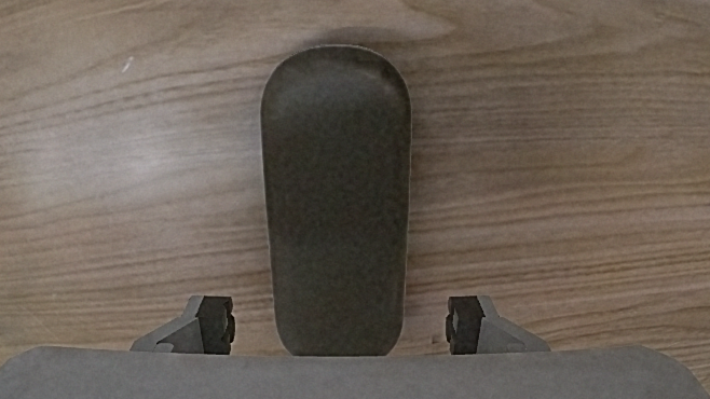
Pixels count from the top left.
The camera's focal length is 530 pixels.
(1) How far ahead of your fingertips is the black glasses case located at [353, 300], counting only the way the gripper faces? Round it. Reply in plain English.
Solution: The black glasses case located at [353, 300] lies ahead of the gripper tips, along the gripper axis, by 0.05m.
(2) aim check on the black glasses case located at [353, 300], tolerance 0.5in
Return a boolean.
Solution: False
